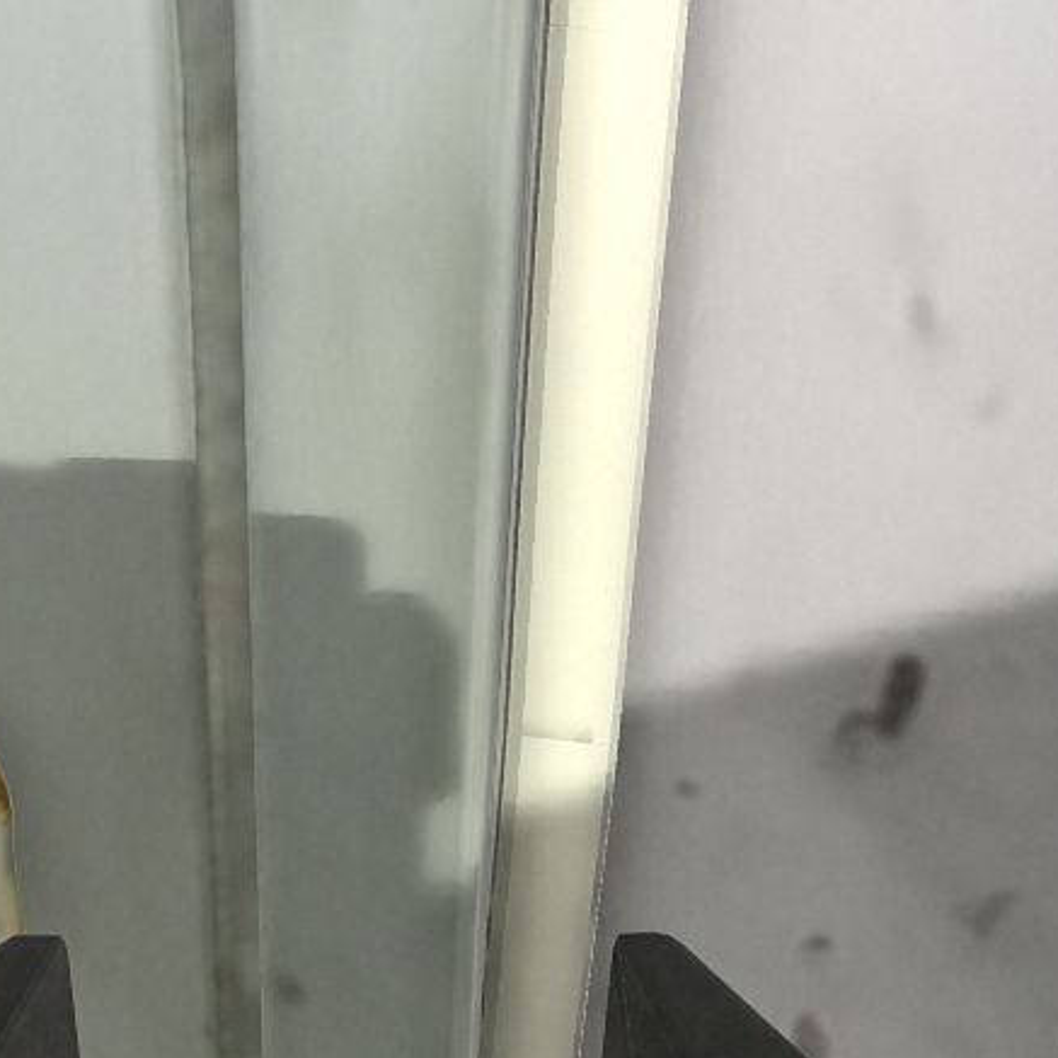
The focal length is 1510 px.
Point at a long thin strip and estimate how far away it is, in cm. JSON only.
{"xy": [587, 504], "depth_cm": 12.7}
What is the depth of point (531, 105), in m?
0.12
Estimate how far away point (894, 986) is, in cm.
15.6
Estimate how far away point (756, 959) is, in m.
0.16
